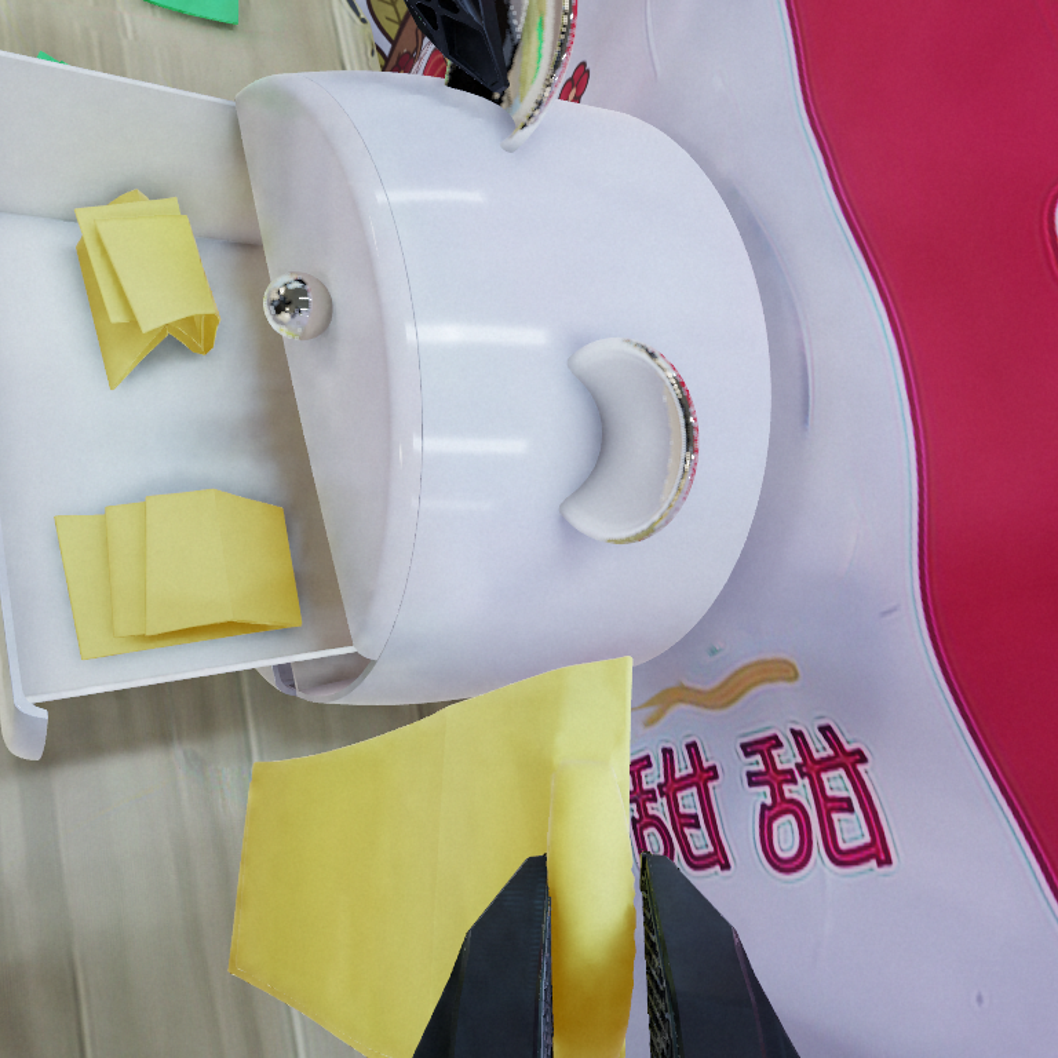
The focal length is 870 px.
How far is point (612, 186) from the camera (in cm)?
29.9
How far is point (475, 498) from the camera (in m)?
0.26
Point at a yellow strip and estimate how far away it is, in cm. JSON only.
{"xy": [183, 594], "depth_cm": 31.0}
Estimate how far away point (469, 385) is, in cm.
25.4
